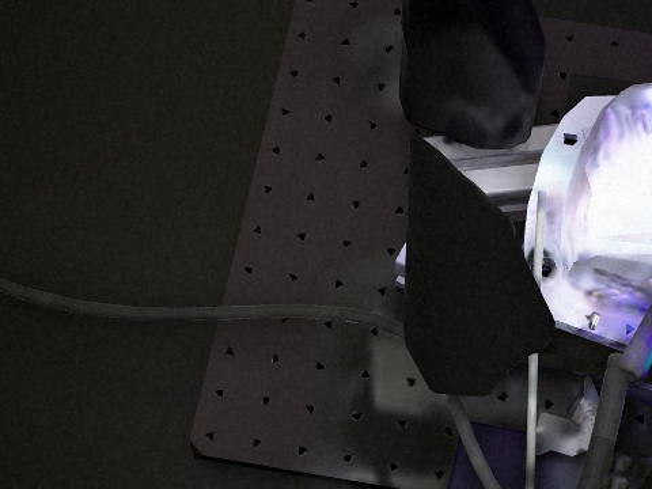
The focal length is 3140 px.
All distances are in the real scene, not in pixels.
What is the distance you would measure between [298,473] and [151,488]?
0.081 metres

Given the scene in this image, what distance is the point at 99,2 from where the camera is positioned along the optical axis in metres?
1.853

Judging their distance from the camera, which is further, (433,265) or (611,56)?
(611,56)

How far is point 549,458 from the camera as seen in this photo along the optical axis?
1.684 m

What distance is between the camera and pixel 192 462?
1722 mm

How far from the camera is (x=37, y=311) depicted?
1.766 meters

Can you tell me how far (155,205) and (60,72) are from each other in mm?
105

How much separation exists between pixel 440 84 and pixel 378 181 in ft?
0.263

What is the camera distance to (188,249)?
1779 millimetres

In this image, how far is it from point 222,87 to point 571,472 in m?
0.321

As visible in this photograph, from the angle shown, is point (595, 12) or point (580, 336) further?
point (595, 12)

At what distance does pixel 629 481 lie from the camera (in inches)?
65.96

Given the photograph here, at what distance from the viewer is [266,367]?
5.683ft

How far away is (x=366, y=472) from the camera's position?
1703 mm

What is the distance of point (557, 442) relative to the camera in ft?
5.499

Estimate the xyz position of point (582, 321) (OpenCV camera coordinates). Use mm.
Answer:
(136, 41, 1669)

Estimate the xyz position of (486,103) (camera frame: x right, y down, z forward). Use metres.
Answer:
(0.088, -0.077, 1.719)

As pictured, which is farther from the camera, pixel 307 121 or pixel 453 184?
pixel 307 121

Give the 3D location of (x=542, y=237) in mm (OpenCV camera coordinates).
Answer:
(116, -4, 1681)

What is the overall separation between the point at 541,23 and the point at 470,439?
11.47 inches

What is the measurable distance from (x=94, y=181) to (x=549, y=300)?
289 millimetres
